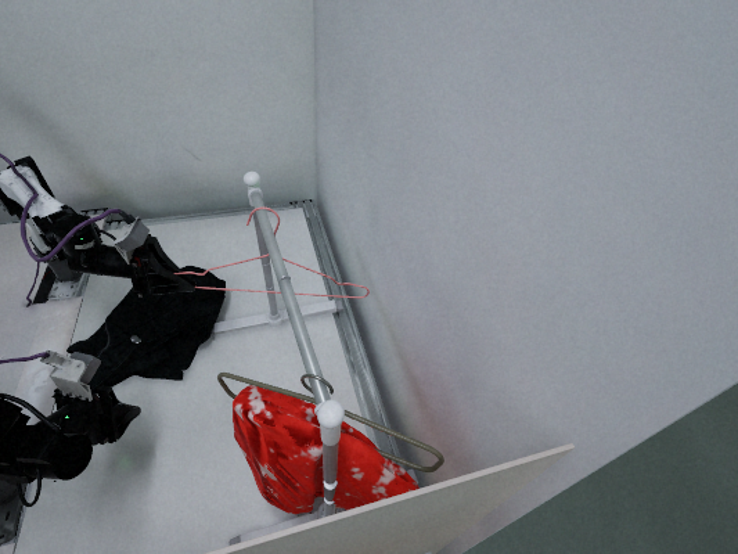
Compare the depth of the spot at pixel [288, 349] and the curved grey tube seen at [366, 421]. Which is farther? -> The spot at pixel [288, 349]
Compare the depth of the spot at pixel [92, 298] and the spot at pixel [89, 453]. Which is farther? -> The spot at pixel [92, 298]
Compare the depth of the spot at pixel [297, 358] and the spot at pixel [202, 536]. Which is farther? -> The spot at pixel [297, 358]
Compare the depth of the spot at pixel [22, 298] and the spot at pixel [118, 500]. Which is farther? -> The spot at pixel [22, 298]
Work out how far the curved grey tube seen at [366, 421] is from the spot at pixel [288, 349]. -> 560mm
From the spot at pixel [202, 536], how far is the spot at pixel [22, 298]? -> 876mm
